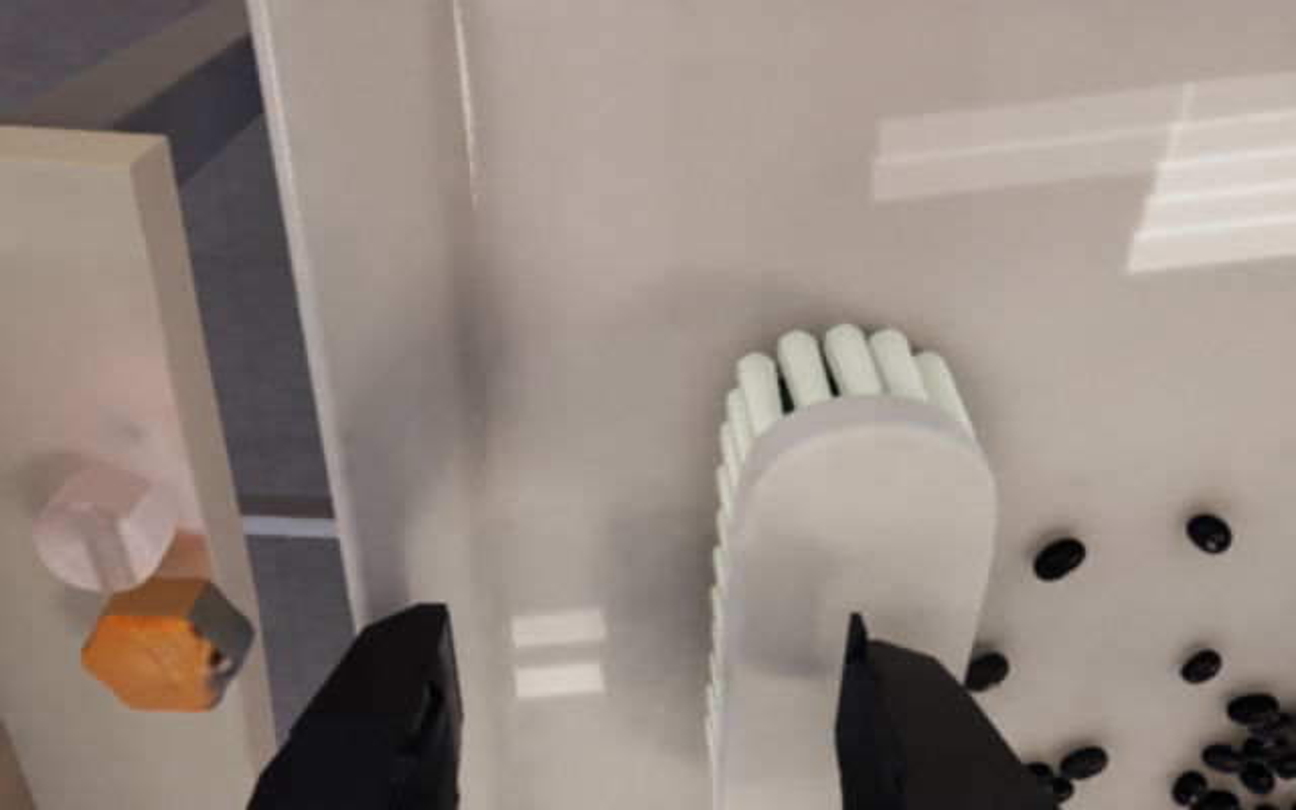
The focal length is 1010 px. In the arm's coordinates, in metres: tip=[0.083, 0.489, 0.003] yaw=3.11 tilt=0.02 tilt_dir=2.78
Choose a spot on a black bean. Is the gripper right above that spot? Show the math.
Black bean: pixel (1252, 703)
Going straight down, the gripper lands at: (648, 515)
Error right in the picture ≈ 0.110 m
Error up in the picture ≈ -0.042 m
Picture right, in the arm's axes = (cos(yaw), sin(yaw)) = (cos(3.11), sin(3.11)) = (-1.000, 0.032)
Picture up, in the arm's axes = (-sin(yaw), cos(yaw)) = (-0.032, -1.000)
Move = error right * picture right + error up * picture up = 0.110 * (-1.000, 0.032) + (-0.042) * (-0.032, -1.000) = (-0.109, 0.046) m
Target = tip + move = (0.083, 0.489) + (-0.109, 0.046) = (-0.026, 0.535) m
Length of the move = sqrt((-0.109)^2 + 0.046^2) = 0.118 m
Lined up (within 0.02 m)? 0.118 >= 0.02, so no
